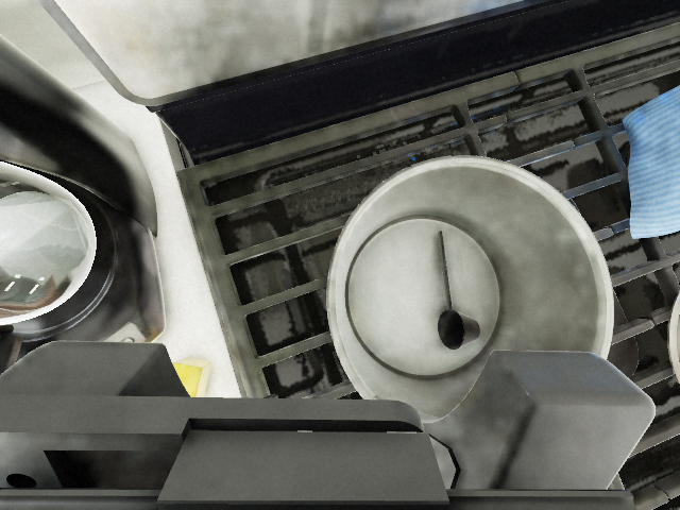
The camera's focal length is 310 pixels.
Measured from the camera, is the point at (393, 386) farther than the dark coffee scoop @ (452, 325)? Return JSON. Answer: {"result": false}
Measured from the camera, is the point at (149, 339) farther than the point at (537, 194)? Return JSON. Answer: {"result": true}
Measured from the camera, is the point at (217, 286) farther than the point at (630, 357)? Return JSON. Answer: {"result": false}
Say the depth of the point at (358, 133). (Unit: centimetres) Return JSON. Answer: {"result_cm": 31.3}
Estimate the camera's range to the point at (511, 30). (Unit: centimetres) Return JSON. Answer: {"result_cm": 32.2}
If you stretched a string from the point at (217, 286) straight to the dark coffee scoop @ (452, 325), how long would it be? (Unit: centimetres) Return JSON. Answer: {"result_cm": 22.5}
